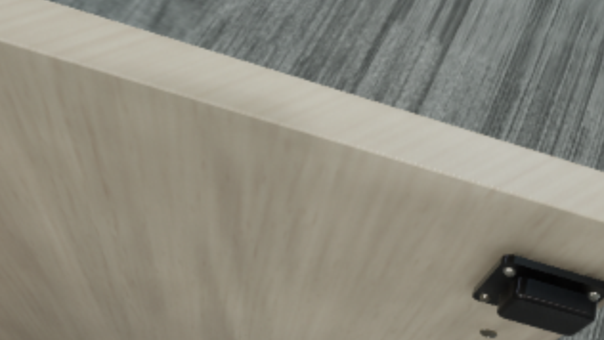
distance between the point at (x=58, y=75) and the cabinet door at (x=165, y=239) (millimeters): 116
range to the point at (x=130, y=73) (millimeters): 243
sensor-to-point at (x=417, y=316) distance (millimeters): 355
the cabinet door at (x=165, y=239) range from camera (millimeters): 353
distance from camera to the point at (x=176, y=159) (millimeters): 281
